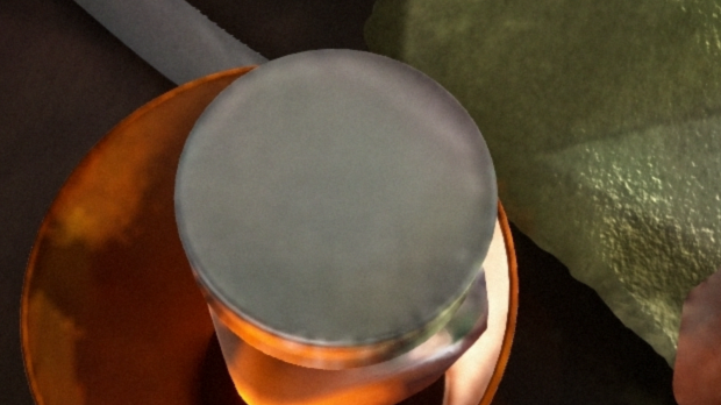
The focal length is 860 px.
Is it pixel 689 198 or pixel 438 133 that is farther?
pixel 689 198

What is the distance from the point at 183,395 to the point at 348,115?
0.106 meters

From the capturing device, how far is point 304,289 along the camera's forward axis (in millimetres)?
104

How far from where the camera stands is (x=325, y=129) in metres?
0.112

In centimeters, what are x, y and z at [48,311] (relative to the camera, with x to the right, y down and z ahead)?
(-5.0, 1.7, 14.0)

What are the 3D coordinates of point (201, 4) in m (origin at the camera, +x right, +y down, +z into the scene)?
(-0.047, -0.059, 0.255)

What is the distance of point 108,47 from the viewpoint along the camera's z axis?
25.1 cm

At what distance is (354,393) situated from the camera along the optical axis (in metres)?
0.131

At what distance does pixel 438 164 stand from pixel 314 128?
0.017 meters

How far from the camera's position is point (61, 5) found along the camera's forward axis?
0.846ft

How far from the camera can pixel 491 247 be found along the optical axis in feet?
0.466

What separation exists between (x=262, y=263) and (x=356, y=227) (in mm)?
12

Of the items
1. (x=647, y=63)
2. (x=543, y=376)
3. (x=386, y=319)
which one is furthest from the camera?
(x=543, y=376)

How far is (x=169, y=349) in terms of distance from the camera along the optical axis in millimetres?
190

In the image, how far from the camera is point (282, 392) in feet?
0.400

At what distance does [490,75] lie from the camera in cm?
18.1

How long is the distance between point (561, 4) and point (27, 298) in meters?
0.115

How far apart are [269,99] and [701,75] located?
0.326ft

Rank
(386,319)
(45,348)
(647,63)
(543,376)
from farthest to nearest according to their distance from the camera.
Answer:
1. (543,376)
2. (647,63)
3. (45,348)
4. (386,319)

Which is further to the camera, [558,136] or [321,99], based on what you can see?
[558,136]

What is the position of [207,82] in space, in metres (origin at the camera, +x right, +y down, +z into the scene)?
(-0.026, -0.021, 0.147)

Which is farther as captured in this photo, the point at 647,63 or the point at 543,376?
the point at 543,376

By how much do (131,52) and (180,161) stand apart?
5.95 inches
